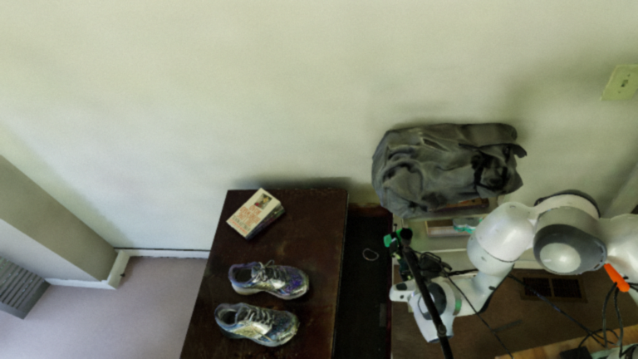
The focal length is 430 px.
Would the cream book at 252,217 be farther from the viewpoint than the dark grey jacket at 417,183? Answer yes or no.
yes
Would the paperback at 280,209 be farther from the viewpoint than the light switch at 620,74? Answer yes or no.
yes
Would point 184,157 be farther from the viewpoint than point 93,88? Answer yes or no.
yes
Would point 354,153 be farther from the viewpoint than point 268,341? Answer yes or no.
yes
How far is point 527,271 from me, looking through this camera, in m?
Depth: 2.07 m.
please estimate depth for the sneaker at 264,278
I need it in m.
Close to 1.33 m.
